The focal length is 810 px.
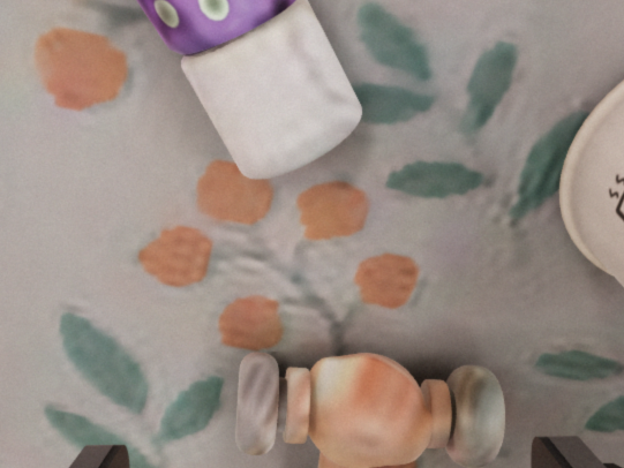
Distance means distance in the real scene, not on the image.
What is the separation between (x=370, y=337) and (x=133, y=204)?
8.3 cm

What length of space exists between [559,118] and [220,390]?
0.131 meters

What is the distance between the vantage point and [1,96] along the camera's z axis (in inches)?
8.08

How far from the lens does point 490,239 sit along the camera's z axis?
0.769ft

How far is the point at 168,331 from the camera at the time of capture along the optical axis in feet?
0.809

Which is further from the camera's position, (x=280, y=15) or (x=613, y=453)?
(x=613, y=453)

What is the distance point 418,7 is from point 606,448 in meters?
0.169

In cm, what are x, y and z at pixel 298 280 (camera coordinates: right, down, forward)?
(-0.4, 1.4, 23.9)

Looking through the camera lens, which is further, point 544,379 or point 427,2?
point 544,379

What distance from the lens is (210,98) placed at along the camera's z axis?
179 mm

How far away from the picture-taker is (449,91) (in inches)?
8.30

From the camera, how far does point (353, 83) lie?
0.684 ft

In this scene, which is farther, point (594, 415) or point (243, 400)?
point (594, 415)

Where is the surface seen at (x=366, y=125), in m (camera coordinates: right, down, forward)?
(0.014, -0.028, 0.214)

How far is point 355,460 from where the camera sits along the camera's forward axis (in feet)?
0.761

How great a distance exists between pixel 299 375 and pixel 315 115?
8.9 cm

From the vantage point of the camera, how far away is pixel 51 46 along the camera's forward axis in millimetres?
199
